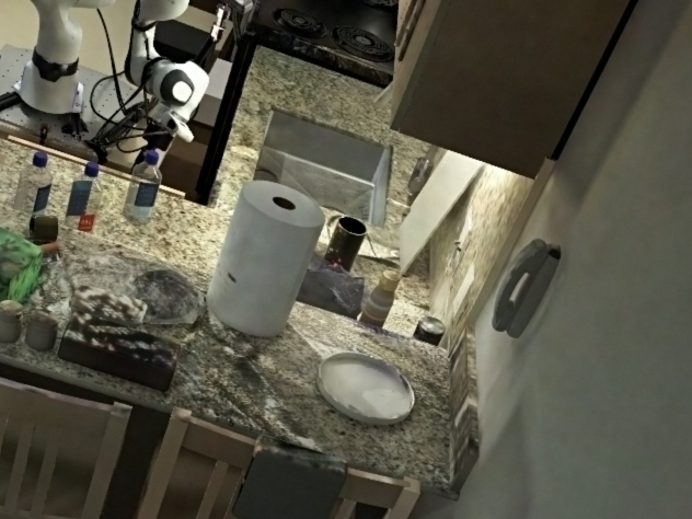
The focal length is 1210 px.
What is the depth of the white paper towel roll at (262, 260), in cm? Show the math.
True size ≈ 31.2 cm
Opposite edges: (236, 329), (290, 187)
Size in pixels = √((290 − 236)² + (329 − 187)²) = 152 px
Distance = focal length × true size ÷ size in pixels = 1210 × 31.2 ÷ 152 = 248.4 cm
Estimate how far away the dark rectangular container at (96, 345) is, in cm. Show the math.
True size ≈ 21.7 cm
Opposite edges: (63, 332), (175, 369)
Size in pixels = √((175 − 63)² + (369 − 332)²) = 118 px
Distance = focal length × true size ÷ size in pixels = 1210 × 21.7 ÷ 118 = 222.5 cm
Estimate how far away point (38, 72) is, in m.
3.206
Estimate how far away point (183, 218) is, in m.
3.013
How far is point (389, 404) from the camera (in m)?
2.503
